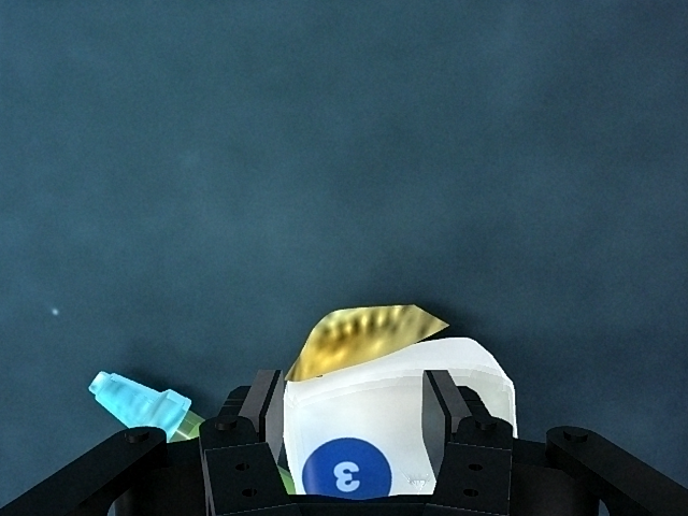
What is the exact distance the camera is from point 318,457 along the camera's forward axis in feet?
0.83

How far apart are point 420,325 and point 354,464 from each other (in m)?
0.07

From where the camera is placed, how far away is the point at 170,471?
13.4 cm

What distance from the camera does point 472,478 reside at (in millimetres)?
109

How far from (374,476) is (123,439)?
14.2 cm

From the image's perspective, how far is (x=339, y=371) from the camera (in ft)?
0.92

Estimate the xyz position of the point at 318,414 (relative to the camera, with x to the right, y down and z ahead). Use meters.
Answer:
(-0.010, 0.062, 0.251)

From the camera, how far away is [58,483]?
117 mm

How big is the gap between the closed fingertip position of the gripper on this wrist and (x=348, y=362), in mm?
87

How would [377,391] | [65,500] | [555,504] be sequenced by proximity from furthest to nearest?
1. [377,391]
2. [555,504]
3. [65,500]

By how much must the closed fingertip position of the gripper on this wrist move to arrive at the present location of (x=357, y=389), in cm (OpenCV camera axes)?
(0.3, 0.9, 7.0)

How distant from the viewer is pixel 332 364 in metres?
0.27

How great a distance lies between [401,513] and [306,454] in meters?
0.15

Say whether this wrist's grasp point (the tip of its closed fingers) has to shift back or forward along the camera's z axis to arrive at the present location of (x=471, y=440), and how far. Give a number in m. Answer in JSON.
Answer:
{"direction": "back", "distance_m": 0.048}

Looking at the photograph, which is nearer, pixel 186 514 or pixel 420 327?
pixel 186 514

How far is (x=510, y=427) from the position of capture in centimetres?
14.1

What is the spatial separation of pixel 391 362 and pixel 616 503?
0.499 ft

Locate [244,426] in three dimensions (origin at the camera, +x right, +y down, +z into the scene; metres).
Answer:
(-0.022, 0.038, 0.142)

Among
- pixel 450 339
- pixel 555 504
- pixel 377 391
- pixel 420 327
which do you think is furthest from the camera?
pixel 450 339

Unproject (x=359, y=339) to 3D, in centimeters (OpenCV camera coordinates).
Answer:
(0.7, 3.5, 27.3)

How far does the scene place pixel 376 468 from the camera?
0.25 meters

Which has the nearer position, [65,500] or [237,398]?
[65,500]

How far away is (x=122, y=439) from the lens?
0.444ft

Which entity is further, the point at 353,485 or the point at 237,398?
the point at 353,485

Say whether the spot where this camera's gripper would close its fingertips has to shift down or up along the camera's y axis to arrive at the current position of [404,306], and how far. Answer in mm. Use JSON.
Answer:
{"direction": "up", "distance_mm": 22}

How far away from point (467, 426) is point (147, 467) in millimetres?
69

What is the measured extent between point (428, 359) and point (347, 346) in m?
0.04
